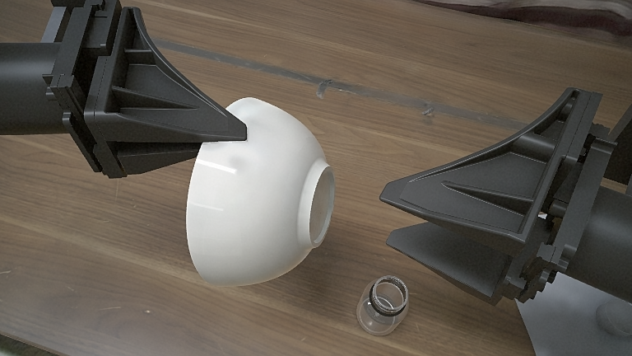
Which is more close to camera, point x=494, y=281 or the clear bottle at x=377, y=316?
point x=494, y=281
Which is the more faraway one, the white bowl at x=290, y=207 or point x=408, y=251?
point x=408, y=251
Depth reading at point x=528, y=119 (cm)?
61.9
